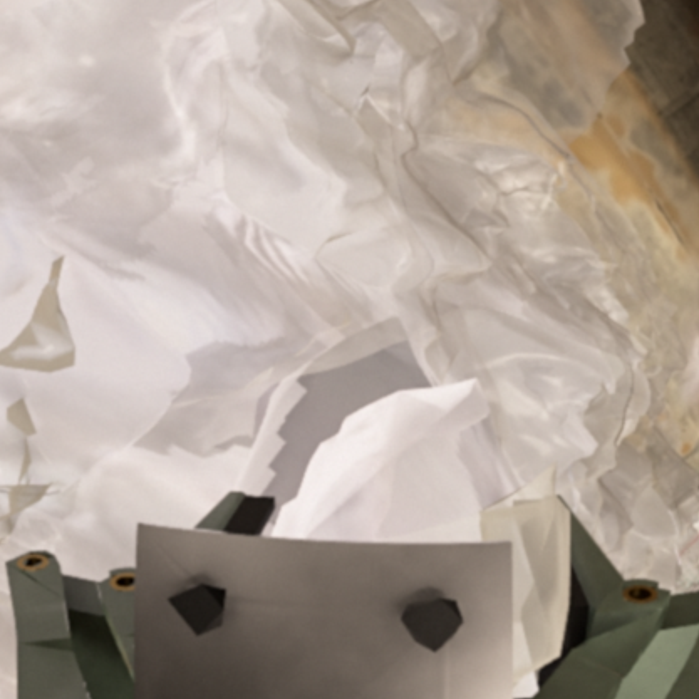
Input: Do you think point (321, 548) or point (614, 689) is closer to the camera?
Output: point (321, 548)
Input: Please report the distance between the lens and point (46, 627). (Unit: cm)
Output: 9.0
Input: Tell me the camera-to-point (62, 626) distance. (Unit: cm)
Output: 9.1
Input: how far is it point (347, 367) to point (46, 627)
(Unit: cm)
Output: 20.3
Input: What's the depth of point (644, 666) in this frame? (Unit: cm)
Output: 9.5
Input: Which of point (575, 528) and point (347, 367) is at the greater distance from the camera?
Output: point (347, 367)
